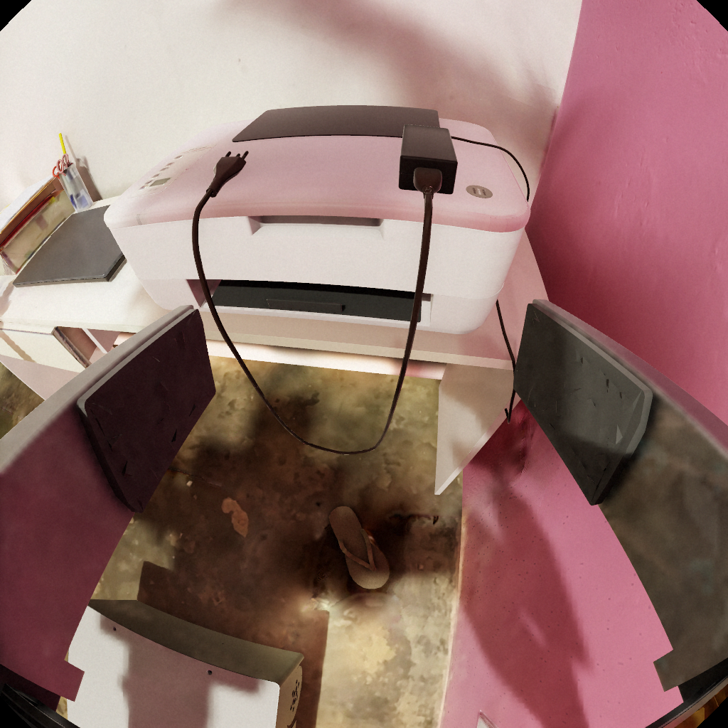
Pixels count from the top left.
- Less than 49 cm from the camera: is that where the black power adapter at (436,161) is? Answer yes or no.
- yes
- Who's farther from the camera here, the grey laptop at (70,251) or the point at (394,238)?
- The grey laptop at (70,251), I'd say.
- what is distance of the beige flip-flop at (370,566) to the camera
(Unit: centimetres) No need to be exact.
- It's roughly 80 cm from the lens.
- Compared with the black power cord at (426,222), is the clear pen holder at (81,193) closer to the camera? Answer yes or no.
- no
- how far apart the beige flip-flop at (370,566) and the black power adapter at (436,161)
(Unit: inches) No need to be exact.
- I'd say 36 in.
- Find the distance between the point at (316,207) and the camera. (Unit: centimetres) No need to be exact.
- The camera is 24 cm from the point at (316,207).
